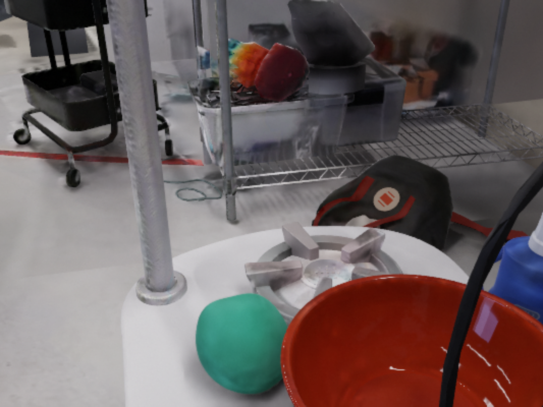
- Looking at this photo, what's the depth of the black trolley at pixel 85,94?
- 188.0 centimetres
- The green ball at pixel 243,345 from the black trolley at pixel 85,94, distance?
- 168.6 centimetres
- What is the depth value of the green ball at pixel 243,345?
- 37.4 centimetres
- Checking: how far is the spot at 44,337 from my camera right now?
- 107.9 centimetres
- Can you measure the spot at 44,337 to the spot at 240,271?
- 71.9 centimetres
- Kindly provide the distance between the spot at 452,354 and the spot at 50,297.
- 111.2 centimetres
- How far into the scene is the spot at 452,354, counting from the camera?
- 22.2 centimetres
